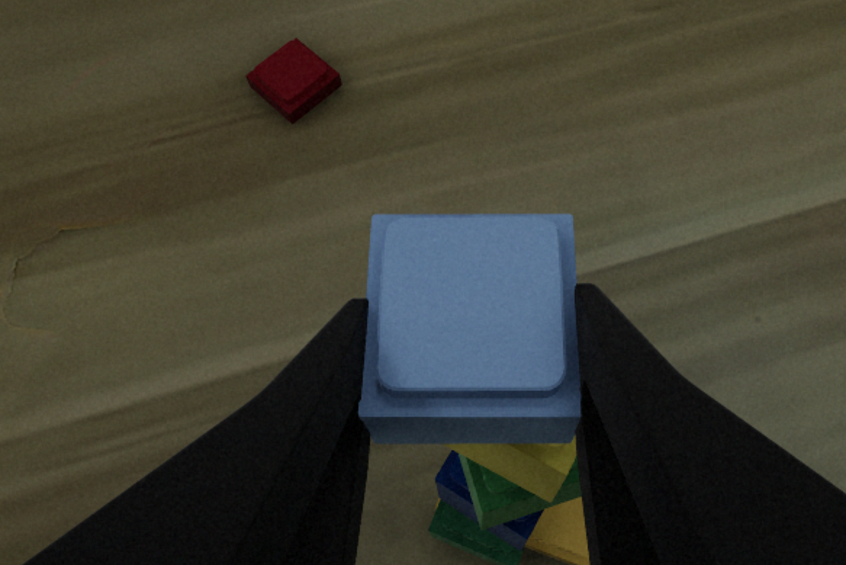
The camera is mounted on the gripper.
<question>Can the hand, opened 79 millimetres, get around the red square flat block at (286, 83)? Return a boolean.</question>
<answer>True</answer>
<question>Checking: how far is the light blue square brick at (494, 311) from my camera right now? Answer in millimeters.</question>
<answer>118 millimetres</answer>
